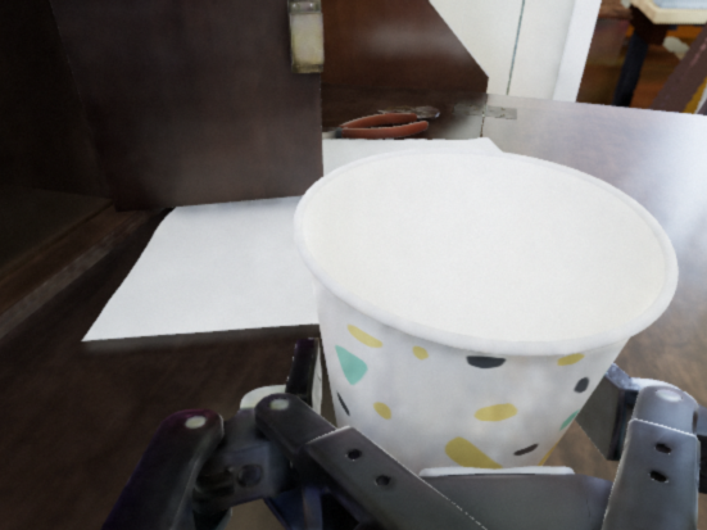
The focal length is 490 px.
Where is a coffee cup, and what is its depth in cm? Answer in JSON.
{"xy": [444, 270], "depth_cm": 17.3}
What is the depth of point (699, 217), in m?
0.36
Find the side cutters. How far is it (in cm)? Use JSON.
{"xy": [350, 127], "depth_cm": 49.5}
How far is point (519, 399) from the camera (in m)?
0.10
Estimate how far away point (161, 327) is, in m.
0.25
